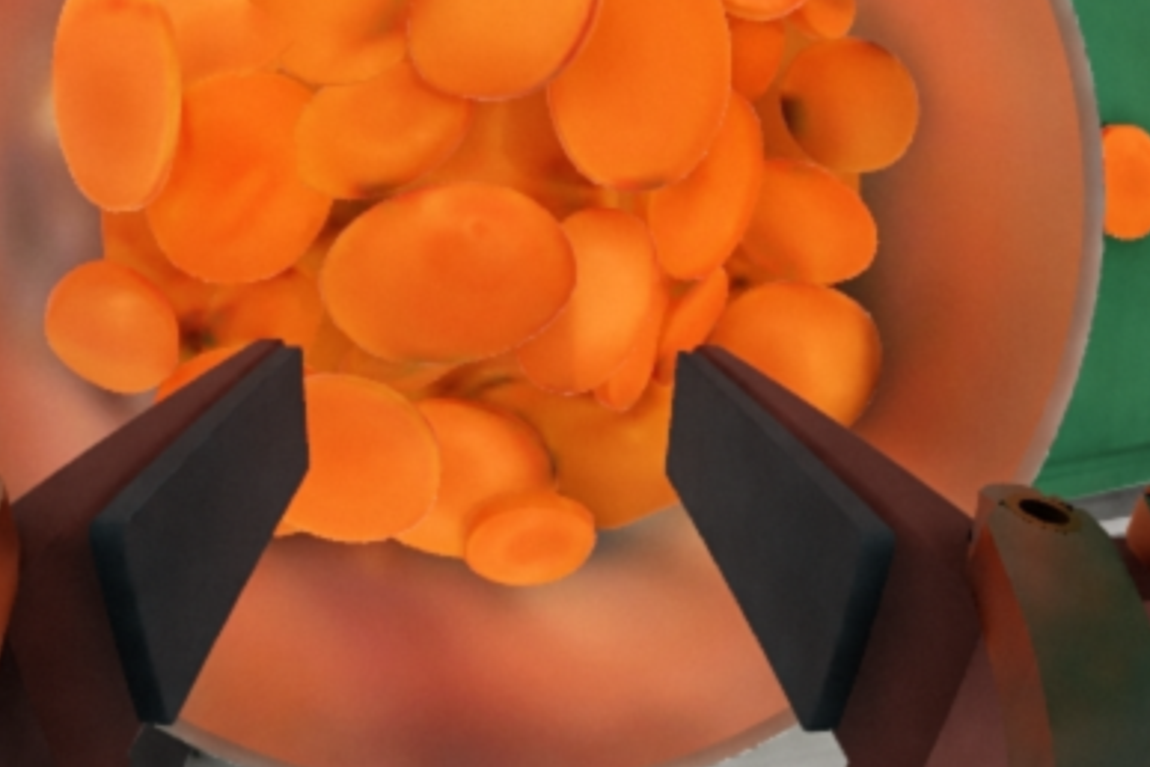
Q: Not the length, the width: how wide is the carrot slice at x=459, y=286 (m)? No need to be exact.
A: 0.03
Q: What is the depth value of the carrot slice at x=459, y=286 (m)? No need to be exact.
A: 0.13
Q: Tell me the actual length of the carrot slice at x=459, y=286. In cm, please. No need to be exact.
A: 4
